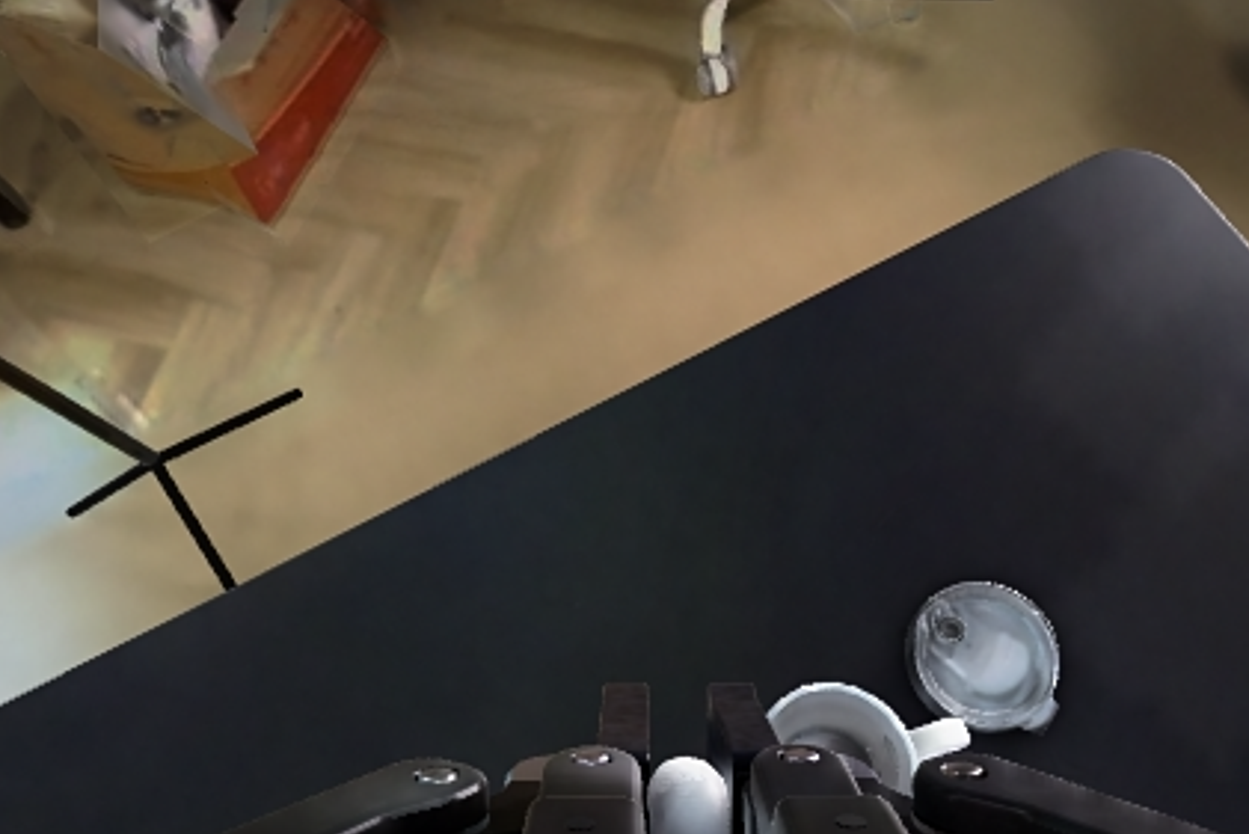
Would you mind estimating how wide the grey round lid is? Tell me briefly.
Around 0.094 m across.

